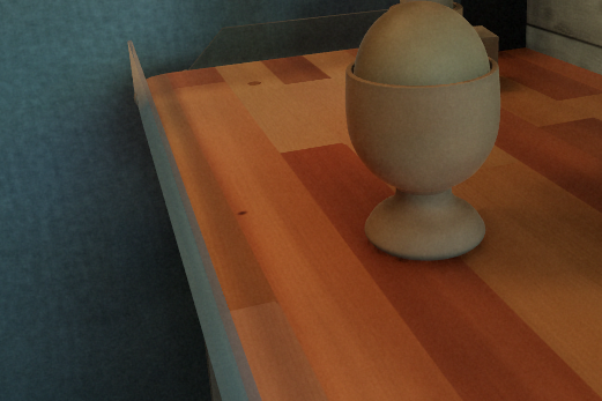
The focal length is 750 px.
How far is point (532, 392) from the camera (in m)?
0.18
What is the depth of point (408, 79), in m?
0.22
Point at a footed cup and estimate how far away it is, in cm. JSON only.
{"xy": [409, 154], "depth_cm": 22.4}
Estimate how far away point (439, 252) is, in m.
0.24
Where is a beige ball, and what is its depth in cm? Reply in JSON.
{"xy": [384, 56], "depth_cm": 22.4}
